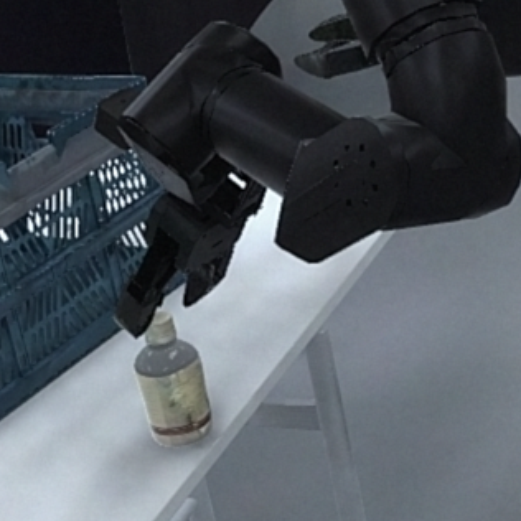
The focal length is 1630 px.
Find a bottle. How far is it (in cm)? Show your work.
Position in the image: (164, 381)
Edges: (163, 343), (184, 446)
Span in pixels = sqrt((184 - 163)**2 + (446 - 343)**2) = 105 px
Actual span ~ 10.6 cm
Distance = focal length * actual span / span in pixels = 1630 * 10.6 / 105 = 164.6 cm
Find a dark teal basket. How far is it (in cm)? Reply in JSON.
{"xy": [28, 332], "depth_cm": 177.0}
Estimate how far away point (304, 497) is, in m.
2.85
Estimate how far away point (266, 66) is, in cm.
128.4
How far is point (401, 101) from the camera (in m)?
1.08
